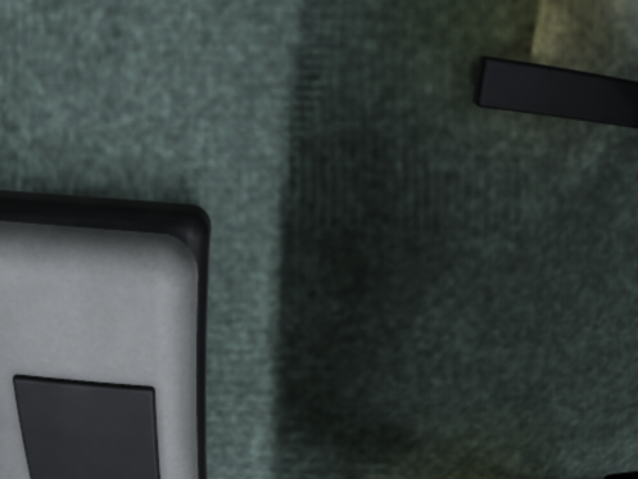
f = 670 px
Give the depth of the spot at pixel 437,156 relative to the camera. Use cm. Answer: 78.9
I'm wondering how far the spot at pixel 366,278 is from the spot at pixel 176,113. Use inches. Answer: 12.1
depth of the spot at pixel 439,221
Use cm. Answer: 82.0
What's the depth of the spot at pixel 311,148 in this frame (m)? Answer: 0.774
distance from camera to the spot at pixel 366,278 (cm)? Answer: 83.8
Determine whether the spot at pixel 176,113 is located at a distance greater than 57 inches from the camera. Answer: no
